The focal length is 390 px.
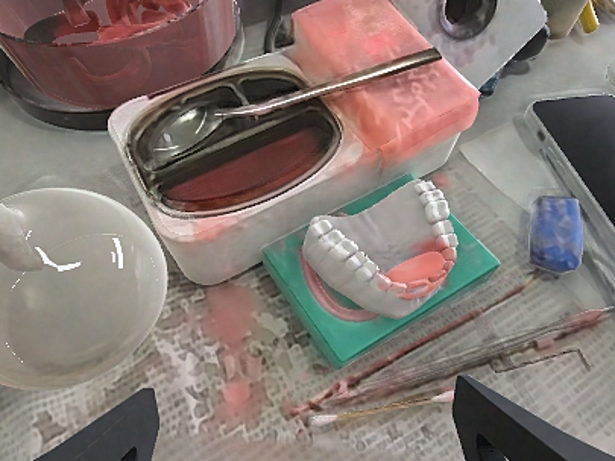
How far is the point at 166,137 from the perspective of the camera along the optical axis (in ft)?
0.727

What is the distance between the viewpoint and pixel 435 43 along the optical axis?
261 millimetres

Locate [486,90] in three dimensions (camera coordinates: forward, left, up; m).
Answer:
(0.295, -0.136, 0.107)

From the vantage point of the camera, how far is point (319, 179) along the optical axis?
0.643ft

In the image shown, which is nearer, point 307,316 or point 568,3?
point 307,316

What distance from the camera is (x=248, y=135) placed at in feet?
0.684

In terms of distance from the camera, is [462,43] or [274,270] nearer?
[274,270]

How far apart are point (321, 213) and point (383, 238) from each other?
0.128ft

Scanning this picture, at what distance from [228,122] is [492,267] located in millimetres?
180

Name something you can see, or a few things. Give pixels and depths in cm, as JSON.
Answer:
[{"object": "pink wax block", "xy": [410, 116], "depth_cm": 20.9}, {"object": "black smartphone", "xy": [608, 163], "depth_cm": 25.2}, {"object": "green block", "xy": [339, 317], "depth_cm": 19.2}]

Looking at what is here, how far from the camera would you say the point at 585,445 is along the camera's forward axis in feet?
0.230

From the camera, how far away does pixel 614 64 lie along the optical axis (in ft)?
1.035

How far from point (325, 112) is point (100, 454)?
186 mm

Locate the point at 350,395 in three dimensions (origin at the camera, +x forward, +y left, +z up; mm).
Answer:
(190, -21, -81)

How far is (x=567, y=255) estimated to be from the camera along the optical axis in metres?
0.216

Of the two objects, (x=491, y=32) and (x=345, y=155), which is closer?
(x=345, y=155)

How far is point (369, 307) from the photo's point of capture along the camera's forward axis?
18.5cm

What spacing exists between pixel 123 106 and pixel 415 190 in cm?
17.1
